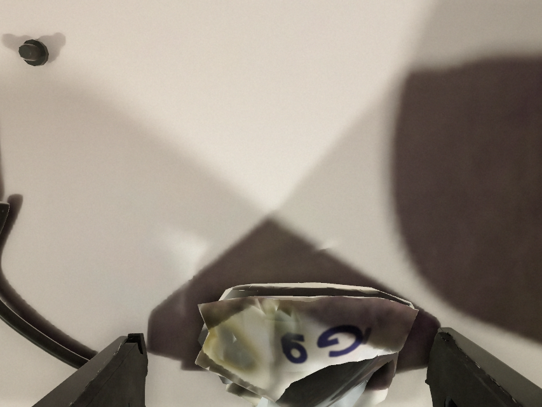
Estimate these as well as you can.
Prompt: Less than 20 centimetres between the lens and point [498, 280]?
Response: Yes.

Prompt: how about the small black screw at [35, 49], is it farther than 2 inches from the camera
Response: Yes.

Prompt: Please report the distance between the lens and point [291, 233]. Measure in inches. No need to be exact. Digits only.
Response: 4

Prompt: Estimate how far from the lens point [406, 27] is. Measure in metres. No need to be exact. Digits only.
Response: 0.08

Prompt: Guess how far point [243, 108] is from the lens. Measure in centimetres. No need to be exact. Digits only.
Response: 9

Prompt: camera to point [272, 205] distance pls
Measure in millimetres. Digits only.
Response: 94

